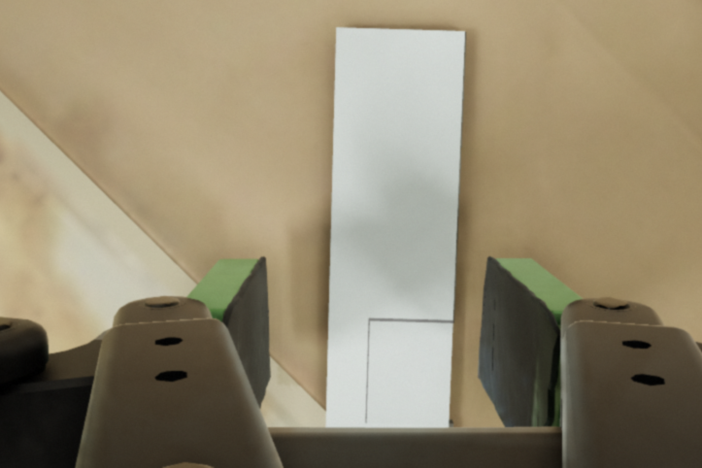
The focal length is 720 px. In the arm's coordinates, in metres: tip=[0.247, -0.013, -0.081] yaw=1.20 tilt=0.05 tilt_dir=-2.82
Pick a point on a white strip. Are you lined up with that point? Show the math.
White strip: at (417, 243)
Spot straight below the gripper: (375, 308)
Error right in the image ≈ 0.009 m
Error up in the image ≈ 0.013 m
Image right, in the arm's axes = (cos(yaw), sin(yaw)) = (cos(1.20), sin(1.20)) = (0.362, 0.932)
Image up, in the arm's axes = (-sin(yaw), cos(yaw)) = (-0.932, 0.362)
Move = error right × image right + error up × image up = 0.009 × (0.362, 0.932) + 0.013 × (-0.932, 0.362) = (-0.009, 0.013) m
New position = tip + move = (0.247, -0.013) + (-0.009, 0.013) = (0.238, 0.000) m
Length of the move = √((-0.009)² + 0.013²) = 0.016 m
Lined up (within 0.02 m)? 0.016 < 0.02, so yes
